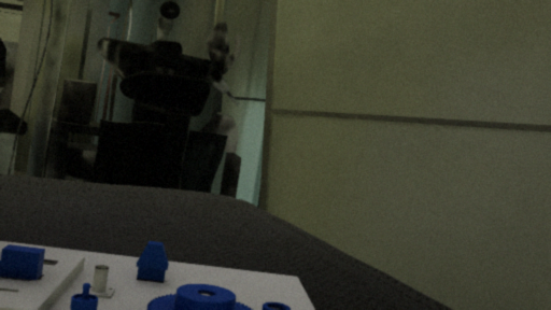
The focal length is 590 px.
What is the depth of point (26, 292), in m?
0.323
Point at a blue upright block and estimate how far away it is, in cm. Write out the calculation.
Position in the image: (151, 257)
Edges: (150, 281), (155, 242)
Apparent span = √((155 - 150)² + (281 - 242)²) = 39 px
Physical span ≈ 2.8 cm
Distance = focal length × physical span / apparent span = 590 × 2.8 / 39 = 42.4 cm
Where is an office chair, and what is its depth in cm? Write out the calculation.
Position in the image: (186, 151)
Edges: (100, 123), (225, 141)
Apparent span = √((225 - 100)² + (141 - 123)²) = 126 px
Physical span ≈ 44.0 cm
Distance = focal length × physical span / apparent span = 590 × 44.0 / 126 = 206.0 cm
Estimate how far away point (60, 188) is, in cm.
78.8
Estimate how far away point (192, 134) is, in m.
2.104
